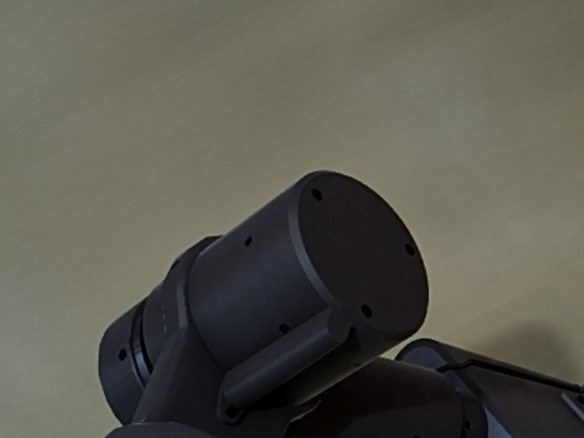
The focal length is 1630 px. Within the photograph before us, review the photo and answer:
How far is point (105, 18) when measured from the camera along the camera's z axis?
1220mm

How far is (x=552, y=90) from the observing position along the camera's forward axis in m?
1.059

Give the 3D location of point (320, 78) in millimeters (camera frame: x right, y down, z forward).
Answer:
(19, -95, 1117)

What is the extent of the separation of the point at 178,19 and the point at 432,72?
20.8 centimetres

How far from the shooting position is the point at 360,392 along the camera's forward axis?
0.581 metres

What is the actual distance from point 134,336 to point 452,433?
0.141 meters

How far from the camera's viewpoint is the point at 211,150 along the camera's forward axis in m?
1.085

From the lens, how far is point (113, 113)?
113.5 cm

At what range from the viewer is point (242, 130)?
109.4cm

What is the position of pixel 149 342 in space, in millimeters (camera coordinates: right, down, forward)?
(-46, 40, 525)

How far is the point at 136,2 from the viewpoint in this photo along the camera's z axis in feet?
4.028

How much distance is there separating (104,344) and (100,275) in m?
0.474

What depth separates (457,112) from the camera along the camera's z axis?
3.486 feet

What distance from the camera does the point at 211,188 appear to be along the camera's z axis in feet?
3.469

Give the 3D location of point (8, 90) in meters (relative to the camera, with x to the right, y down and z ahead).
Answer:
(-0.199, -0.090, 1.178)
